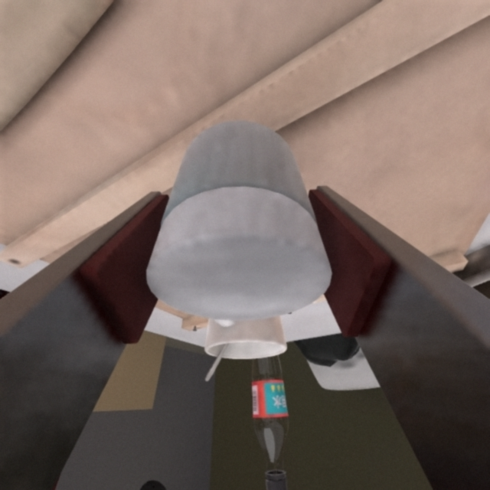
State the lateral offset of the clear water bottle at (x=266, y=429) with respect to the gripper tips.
Right 3.5 cm
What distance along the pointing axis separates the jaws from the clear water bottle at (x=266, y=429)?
3.9 cm
